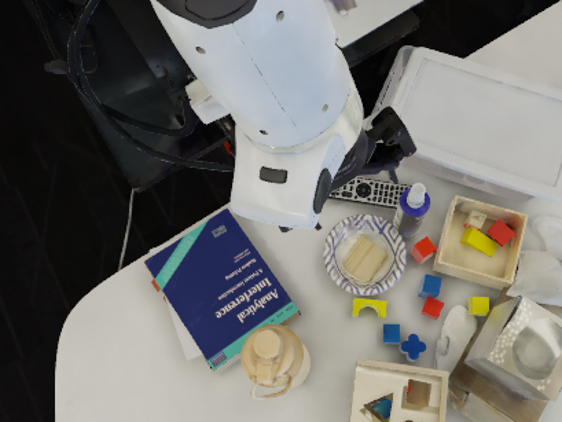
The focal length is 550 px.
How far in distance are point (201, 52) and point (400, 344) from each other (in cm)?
77.1

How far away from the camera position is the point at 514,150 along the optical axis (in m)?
0.926

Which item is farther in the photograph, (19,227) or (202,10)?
(19,227)

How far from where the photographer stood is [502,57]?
1117 millimetres

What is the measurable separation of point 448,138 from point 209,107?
23.75 inches

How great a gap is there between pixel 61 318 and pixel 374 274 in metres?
1.239

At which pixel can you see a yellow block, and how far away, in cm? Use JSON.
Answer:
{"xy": [470, 239], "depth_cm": 97.7}

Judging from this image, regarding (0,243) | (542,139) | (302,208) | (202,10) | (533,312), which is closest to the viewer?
(202,10)

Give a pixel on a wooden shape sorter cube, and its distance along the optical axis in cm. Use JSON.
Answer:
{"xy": [423, 397], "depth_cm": 91.7}

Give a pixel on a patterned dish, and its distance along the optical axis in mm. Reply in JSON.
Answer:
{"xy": [381, 228], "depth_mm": 1002}

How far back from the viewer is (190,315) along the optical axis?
968 mm

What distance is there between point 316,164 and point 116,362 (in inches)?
30.57

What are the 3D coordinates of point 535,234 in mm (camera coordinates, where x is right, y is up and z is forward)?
(474, -43, 992)

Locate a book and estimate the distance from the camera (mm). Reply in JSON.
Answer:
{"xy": [237, 296], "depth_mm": 974}

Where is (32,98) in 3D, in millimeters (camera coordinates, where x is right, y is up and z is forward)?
(-921, 416, 2113)

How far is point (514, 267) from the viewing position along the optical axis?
0.917m

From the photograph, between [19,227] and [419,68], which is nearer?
[419,68]

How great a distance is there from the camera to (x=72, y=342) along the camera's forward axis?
102.7 centimetres

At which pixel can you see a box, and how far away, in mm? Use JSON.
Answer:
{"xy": [531, 359], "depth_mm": 755}

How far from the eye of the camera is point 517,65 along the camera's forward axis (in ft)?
3.632

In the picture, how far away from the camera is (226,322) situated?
0.959 meters

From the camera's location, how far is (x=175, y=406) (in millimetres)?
969
